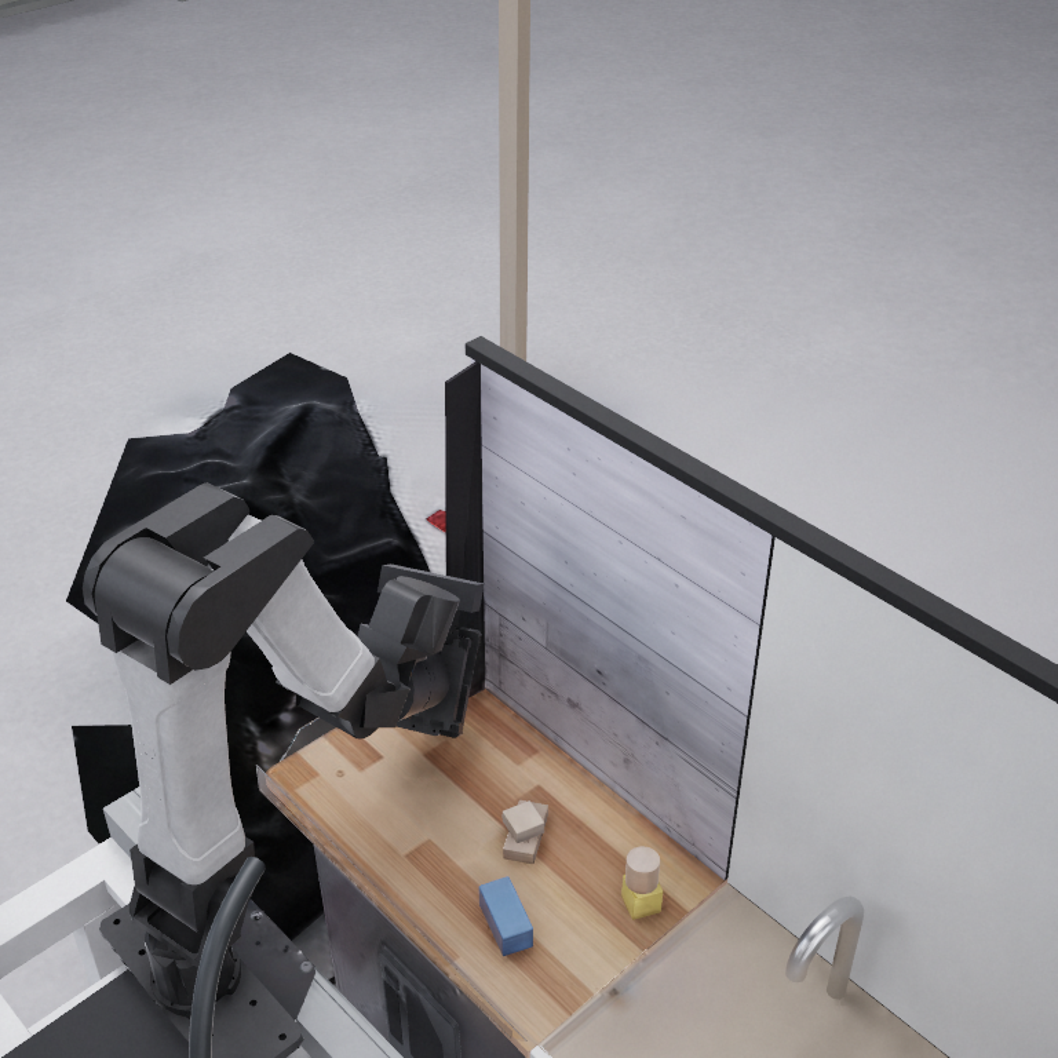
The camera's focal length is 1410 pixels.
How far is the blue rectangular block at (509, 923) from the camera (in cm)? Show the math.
Real size ~ 6.4 cm
Edges: (490, 881), (521, 950)
Apparent size = sqrt((521 - 490)**2 + (950 - 881)**2) = 76 px
Distance = focal length * real size / apparent size = 1410 * 6.4 / 76 = 118.7 cm
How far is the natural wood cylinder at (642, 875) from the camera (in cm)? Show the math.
Real size ~ 4.0 cm
Edges: (642, 845), (642, 894)
Apparent size = 894 - 845 = 49 px
Distance = focal length * real size / apparent size = 1410 * 4.0 / 49 = 115.1 cm
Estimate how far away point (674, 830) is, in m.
1.276
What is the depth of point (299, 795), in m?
1.325
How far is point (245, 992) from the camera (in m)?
1.111
